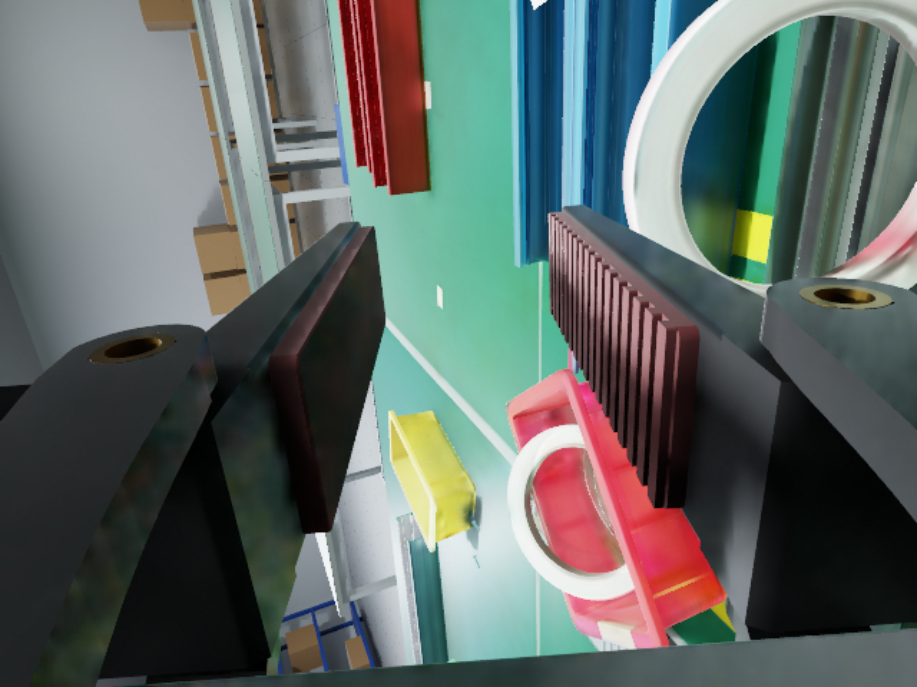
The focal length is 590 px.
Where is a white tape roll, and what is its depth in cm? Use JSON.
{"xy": [549, 567], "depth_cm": 37.0}
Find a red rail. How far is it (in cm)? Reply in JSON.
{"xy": [391, 156], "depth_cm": 56.7}
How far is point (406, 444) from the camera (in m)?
0.685
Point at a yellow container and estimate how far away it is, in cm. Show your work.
Position in the image: (431, 468)
Edge pixels: (406, 415), (458, 533)
Size in pixels = sqrt((458 - 406)^2 + (533 - 415)^2) = 129 px
Real size: about 15.5 cm
Depth = focal length * real size / size in pixels = 590 * 15.5 / 129 = 70.9 cm
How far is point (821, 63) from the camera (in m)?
0.164
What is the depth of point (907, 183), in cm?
18.8
